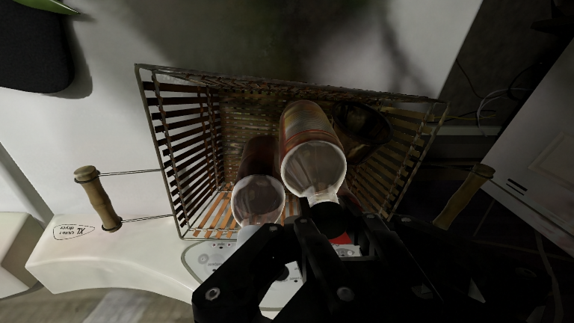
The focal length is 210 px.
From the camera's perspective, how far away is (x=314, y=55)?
0.916 feet

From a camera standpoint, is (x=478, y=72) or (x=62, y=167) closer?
(x=62, y=167)

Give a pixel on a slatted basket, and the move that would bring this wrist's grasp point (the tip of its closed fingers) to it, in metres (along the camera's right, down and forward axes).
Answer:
(466, 192), offset (0.197, 0.002, 0.091)

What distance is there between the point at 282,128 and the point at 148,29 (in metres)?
0.203

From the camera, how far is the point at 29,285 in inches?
15.39

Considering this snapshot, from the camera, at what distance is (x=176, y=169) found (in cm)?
26.9

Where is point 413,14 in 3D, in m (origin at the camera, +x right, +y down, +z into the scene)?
(0.160, -0.186, 0.260)

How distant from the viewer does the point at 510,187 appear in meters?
1.180

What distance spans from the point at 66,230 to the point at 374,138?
57.2 cm

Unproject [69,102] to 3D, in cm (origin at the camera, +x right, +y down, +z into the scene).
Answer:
(-30.7, -8.3, 29.2)

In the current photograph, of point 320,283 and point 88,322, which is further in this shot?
point 88,322

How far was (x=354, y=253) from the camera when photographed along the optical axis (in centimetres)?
41.1

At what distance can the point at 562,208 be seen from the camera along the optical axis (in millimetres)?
971

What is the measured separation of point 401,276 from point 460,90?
1637mm

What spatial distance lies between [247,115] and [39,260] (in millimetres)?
439

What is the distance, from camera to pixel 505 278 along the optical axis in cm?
7.9

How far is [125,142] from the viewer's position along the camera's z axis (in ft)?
1.080

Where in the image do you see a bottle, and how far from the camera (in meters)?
[322, 166], 0.178 meters

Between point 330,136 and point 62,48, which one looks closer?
point 330,136
